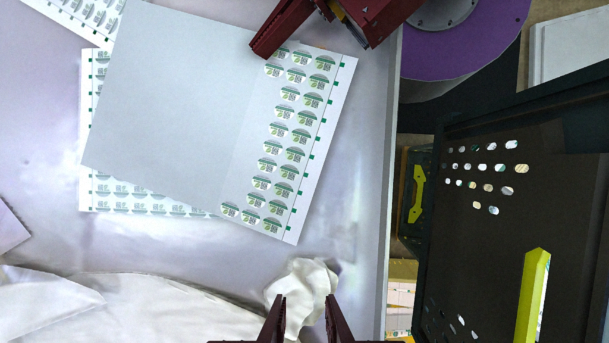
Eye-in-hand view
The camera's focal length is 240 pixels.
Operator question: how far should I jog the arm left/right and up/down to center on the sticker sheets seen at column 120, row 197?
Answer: 23.1 centimetres left, 8.5 centimetres up
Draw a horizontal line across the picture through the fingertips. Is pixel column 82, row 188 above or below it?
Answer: above
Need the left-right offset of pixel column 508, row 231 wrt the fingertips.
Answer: 19.6 centimetres right
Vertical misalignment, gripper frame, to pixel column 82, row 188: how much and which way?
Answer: 9.6 centimetres up
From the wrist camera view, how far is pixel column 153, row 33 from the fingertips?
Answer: about 34.2 centimetres
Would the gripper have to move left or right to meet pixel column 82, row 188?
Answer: left
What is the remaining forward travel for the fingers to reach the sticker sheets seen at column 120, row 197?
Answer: about 11.3 centimetres
